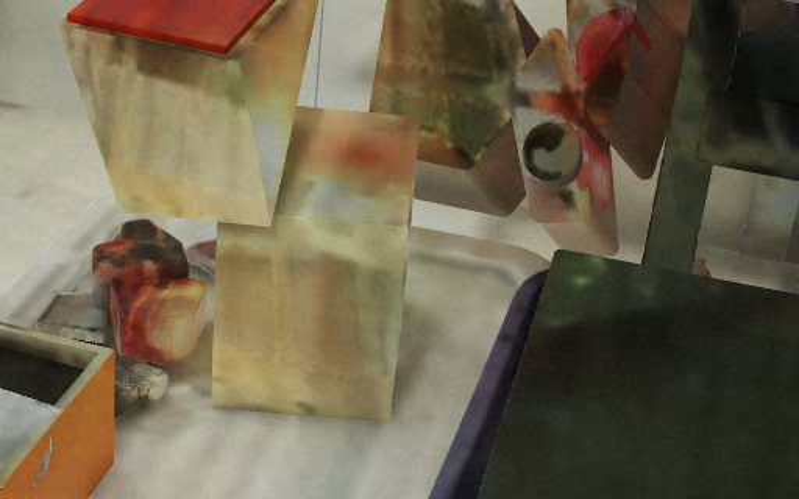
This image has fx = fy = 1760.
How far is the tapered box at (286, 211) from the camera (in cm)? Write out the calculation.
Actual span: about 14.6 cm
Edges: (120, 211), (411, 211)
Span in the image = 411 - 120 = 291 px
Depth = focal length * actual span / span in the image = 1760 * 14.6 / 291 = 88.3 cm
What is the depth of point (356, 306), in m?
0.90
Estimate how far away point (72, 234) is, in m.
1.07
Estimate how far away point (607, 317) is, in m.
0.96
